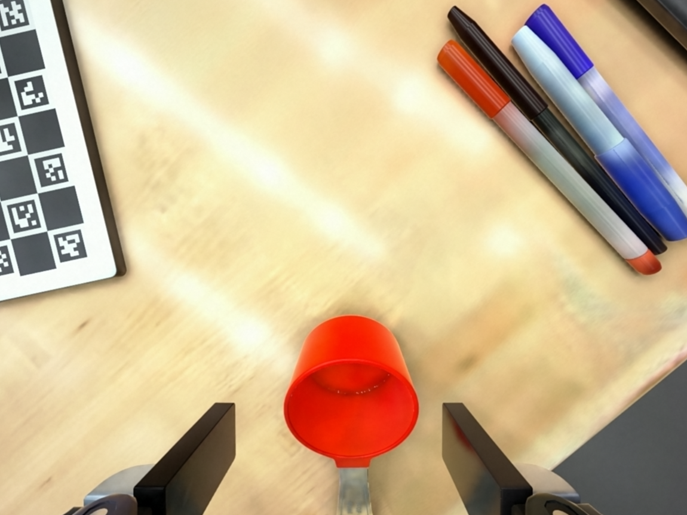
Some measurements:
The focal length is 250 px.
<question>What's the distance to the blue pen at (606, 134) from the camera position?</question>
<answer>122 millimetres</answer>
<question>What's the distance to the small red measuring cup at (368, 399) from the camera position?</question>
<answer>127 millimetres</answer>
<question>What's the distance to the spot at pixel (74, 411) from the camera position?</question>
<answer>139 millimetres</answer>
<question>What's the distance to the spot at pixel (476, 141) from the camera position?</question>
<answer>135 millimetres</answer>
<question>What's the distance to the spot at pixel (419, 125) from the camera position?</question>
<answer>136 millimetres</answer>
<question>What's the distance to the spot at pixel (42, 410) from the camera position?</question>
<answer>140 millimetres</answer>
